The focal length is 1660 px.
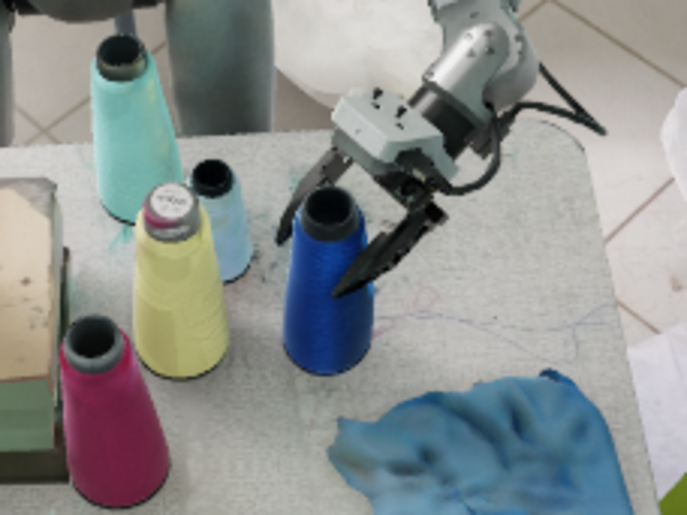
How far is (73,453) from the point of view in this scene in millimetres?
1102

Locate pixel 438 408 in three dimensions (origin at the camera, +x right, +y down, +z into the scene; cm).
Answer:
(6.5, 10.5, 117.7)

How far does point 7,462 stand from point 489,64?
16.79 inches

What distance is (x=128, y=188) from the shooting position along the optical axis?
123.5 centimetres

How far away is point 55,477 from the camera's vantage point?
1.14 metres

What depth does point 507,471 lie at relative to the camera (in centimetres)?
114.6

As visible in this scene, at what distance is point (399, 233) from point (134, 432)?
21.4cm

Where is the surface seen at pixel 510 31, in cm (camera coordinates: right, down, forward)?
(10.5, -14.3, 106.2)

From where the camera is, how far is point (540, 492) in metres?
1.14

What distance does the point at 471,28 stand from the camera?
3.489ft

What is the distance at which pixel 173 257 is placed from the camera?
108.2 cm

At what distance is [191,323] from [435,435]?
0.603 ft

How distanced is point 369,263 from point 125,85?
22.8 cm

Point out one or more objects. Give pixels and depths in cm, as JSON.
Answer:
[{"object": "yellow thread cone", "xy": [170, 275], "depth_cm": 109.6}, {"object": "blue thread cone", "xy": [314, 332], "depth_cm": 112.8}, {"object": "aqua thread cone", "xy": [137, 109], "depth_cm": 117.3}, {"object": "magenta thread cone", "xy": [116, 420], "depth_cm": 105.5}]

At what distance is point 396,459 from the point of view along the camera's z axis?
1.14 metres
